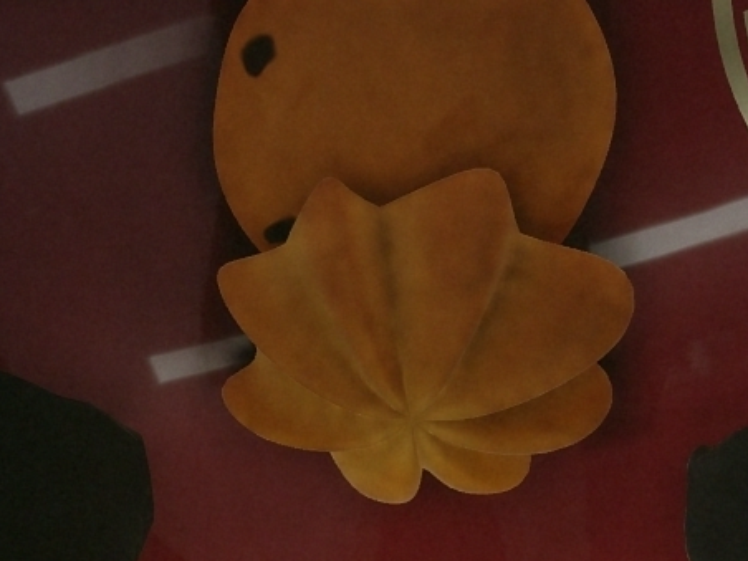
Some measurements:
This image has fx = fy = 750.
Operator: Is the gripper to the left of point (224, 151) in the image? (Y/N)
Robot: N
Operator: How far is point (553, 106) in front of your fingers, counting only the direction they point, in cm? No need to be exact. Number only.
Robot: 1
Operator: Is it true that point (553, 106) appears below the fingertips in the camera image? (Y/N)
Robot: N
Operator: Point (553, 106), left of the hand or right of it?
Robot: right
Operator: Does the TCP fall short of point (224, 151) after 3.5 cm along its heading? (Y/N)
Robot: N
